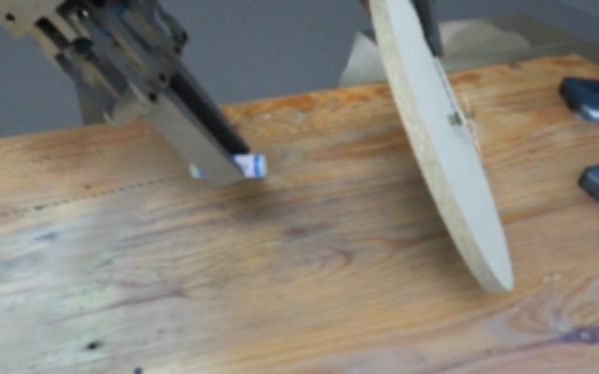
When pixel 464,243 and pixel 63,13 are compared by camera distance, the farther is pixel 464,243.
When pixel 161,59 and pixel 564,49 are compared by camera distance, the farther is pixel 564,49.
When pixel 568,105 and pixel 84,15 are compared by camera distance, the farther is pixel 568,105.
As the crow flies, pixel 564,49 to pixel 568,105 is 49 centimeters.
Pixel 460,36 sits 104 centimeters from the camera.
